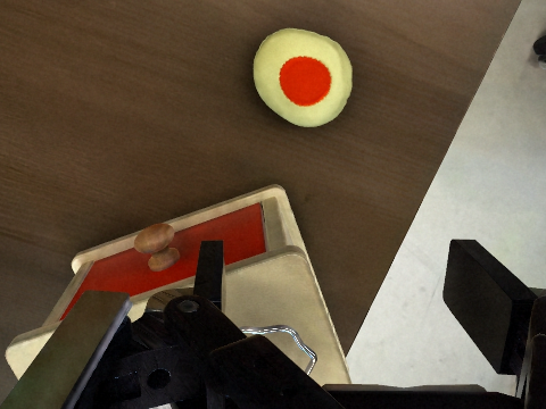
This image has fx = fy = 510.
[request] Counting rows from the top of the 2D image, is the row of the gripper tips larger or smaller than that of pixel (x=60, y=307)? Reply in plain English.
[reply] The row number is smaller for the gripper tips.
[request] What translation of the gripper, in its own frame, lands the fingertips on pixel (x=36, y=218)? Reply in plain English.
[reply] Measured from the fingertips in gripper coordinates, pixel (x=36, y=218) lies 6.3 inches left, 2.0 inches down and 6.2 inches forward.
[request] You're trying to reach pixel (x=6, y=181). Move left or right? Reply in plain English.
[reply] Relative to the gripper, pixel (x=6, y=181) is on the left.
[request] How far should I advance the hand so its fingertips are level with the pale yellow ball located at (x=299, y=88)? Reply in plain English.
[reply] The forward distance from the fingertips along the gripper's pointing direction to the pale yellow ball located at (x=299, y=88) is 4.9 inches.
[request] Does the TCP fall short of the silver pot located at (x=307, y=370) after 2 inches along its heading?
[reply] no
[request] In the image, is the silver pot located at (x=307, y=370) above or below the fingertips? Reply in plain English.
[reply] The silver pot located at (x=307, y=370) appears below the fingertips in the image.
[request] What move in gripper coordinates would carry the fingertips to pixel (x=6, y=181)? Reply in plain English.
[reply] Measured from the fingertips in the tool frame, pixel (x=6, y=181) lies 7.0 inches left, 1.0 inches down and 6.2 inches forward.
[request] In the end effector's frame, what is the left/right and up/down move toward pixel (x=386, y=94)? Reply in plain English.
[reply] The horizontal and vertical correction to target pixel (x=386, y=94) is 2.3 inches right and 1.2 inches up.
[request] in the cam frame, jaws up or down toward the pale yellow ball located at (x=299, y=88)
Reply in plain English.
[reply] To be aimed dead at the pale yellow ball located at (x=299, y=88), I should move in my camera view up.
